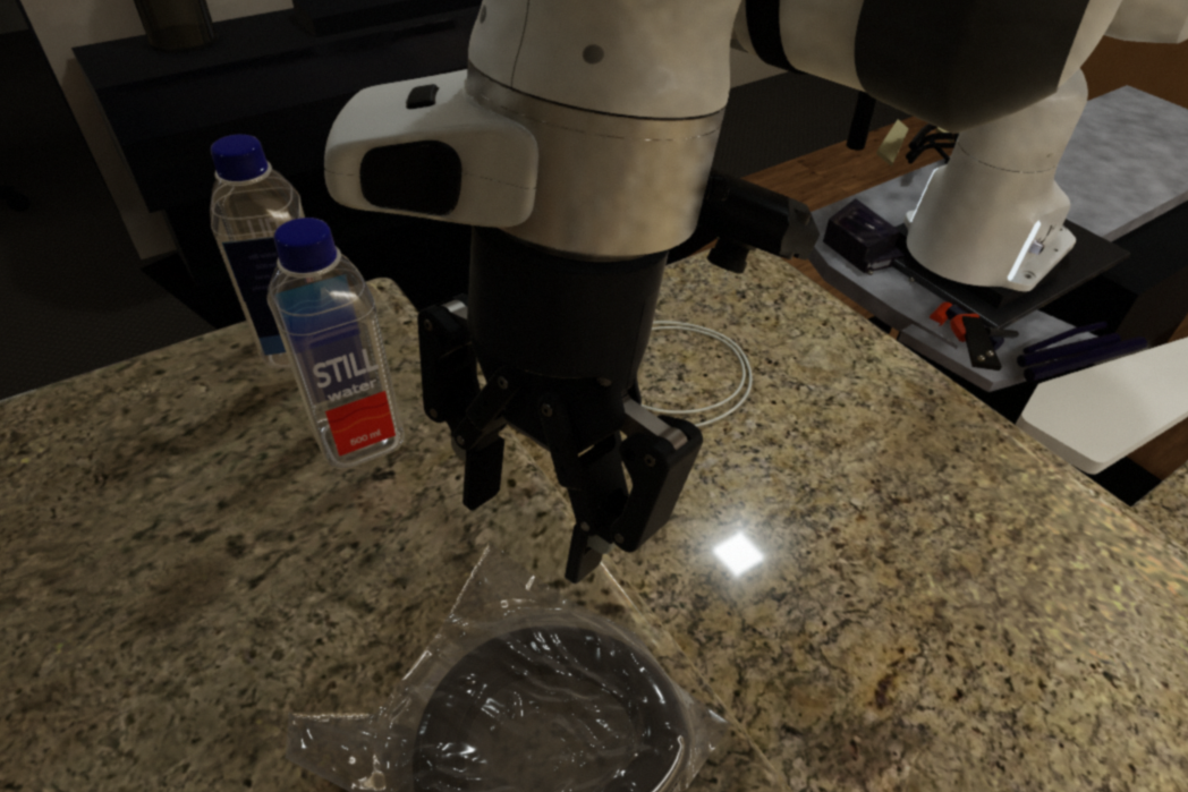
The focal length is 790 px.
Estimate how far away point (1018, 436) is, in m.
0.767
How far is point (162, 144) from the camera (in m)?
1.795
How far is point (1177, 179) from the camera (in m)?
1.207
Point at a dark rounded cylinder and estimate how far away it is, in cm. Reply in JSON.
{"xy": [169, 17], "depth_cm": 180.6}
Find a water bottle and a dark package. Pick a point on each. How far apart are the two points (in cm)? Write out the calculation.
Water bottle: pixel (339, 408), depth ~ 51.5 cm
Dark package: pixel (590, 740), depth ~ 39.7 cm
Gap in the image plane ~ 23.5 cm
Depth gap = 51.5 - 39.7 = 11.8 cm
Straight-line distance = sqrt(gap in the image plane**2 + depth gap**2) = sqrt(23.5**2 + 11.8**2) = 26.3 cm
